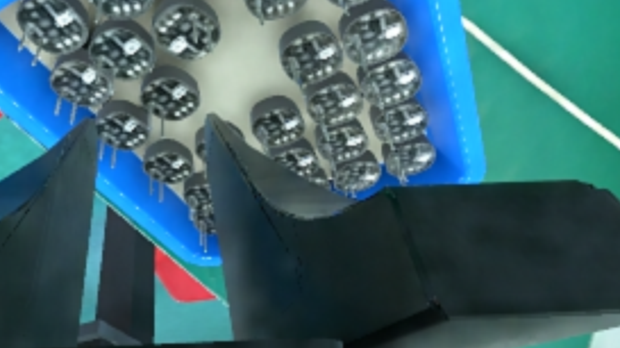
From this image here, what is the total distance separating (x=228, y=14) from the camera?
0.18 metres

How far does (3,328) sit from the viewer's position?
63 millimetres

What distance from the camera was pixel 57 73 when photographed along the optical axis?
0.548ft

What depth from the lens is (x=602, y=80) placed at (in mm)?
272

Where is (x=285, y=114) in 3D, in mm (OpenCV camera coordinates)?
(-17, -29, 220)

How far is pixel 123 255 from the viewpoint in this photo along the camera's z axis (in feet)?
1.82

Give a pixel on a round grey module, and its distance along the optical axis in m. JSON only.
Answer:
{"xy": [162, 101], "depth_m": 0.194}

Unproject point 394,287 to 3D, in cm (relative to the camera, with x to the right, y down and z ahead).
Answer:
(0.5, 0.9, 4.2)

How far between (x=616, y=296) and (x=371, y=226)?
16 millimetres

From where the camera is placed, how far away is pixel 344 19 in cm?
19.1

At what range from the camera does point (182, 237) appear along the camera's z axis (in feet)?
0.90

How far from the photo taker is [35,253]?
0.08 meters
